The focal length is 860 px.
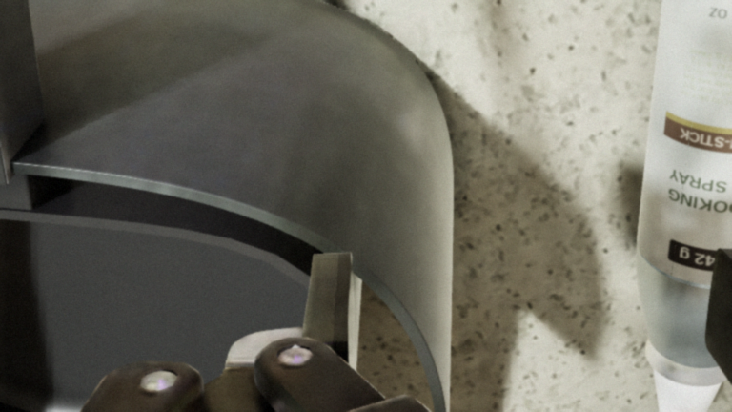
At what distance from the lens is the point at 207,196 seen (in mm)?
205

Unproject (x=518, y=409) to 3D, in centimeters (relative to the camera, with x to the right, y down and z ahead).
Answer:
(7.5, 10.1, 42.5)

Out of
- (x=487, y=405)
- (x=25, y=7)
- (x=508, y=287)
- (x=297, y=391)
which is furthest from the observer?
(x=487, y=405)

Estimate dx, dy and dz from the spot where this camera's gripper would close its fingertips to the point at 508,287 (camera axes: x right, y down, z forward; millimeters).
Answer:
(32, 21, 213)

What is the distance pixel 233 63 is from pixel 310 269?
72mm

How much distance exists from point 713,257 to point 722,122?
0.053 meters

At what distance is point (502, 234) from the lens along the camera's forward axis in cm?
37.3

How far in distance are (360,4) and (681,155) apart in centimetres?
12.8

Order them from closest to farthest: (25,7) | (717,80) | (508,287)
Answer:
(25,7), (717,80), (508,287)

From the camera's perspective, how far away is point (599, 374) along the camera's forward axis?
41.0cm

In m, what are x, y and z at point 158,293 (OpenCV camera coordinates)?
(-0.094, 0.040, 0.391)

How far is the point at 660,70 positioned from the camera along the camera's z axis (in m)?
0.298

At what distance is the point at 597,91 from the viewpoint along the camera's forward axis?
0.336 meters

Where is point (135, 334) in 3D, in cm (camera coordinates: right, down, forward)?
(-10.8, 6.0, 40.5)

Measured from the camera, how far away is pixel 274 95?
252 millimetres

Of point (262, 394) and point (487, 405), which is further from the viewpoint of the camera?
point (487, 405)

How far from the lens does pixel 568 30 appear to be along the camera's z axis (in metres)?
0.324

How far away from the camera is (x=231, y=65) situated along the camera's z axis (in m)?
0.261

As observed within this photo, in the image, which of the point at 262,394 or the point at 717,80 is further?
the point at 717,80

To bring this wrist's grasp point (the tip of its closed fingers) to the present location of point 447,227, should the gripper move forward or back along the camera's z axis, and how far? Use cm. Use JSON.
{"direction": "forward", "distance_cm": 12.1}

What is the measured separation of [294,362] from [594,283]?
0.286 meters

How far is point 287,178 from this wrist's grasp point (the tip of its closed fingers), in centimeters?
7.3

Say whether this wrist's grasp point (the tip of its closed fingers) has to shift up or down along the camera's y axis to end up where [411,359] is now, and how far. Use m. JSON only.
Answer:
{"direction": "down", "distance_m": 0.058}

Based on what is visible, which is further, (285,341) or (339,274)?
(339,274)

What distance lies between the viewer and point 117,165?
207mm
